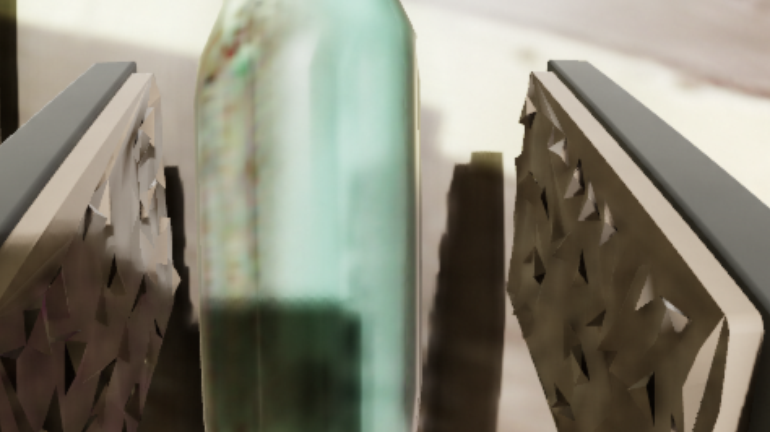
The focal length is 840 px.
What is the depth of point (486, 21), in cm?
10.5
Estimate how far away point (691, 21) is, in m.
0.105
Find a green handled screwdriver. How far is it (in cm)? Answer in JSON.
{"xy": [345, 103], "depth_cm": 8.9}
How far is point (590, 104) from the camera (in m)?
0.065
